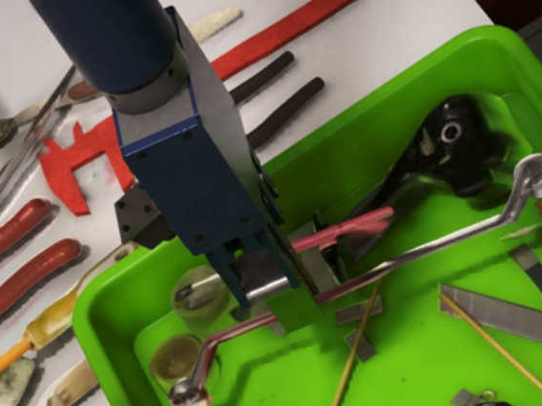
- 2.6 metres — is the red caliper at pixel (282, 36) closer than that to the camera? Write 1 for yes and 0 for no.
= 1
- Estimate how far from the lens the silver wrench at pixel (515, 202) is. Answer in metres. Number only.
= 1.25
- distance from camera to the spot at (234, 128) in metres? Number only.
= 1.18
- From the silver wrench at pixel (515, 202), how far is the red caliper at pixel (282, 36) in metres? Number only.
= 0.25
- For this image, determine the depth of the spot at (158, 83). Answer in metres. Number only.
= 1.11
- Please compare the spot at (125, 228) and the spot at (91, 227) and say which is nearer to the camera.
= spot at (125, 228)
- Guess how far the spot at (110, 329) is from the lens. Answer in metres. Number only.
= 1.34
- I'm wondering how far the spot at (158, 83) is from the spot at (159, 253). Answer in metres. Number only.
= 0.24
